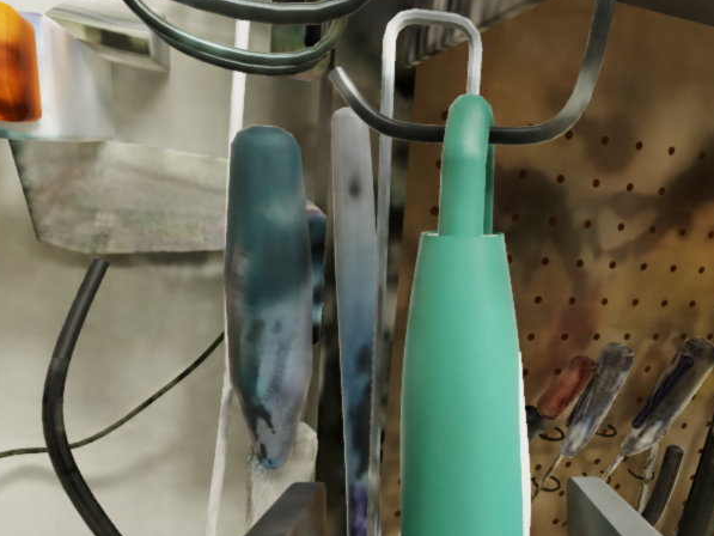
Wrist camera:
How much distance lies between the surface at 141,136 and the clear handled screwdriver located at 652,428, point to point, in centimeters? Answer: 31.6 centimeters
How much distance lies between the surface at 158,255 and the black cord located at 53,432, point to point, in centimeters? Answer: 12.4 centimeters
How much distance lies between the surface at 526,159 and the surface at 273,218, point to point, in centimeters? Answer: 20.5 centimeters
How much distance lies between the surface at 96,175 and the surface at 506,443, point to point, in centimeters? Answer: 25.7 centimeters
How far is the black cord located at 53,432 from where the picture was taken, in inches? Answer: 7.5 inches
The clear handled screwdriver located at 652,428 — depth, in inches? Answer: 10.2 inches
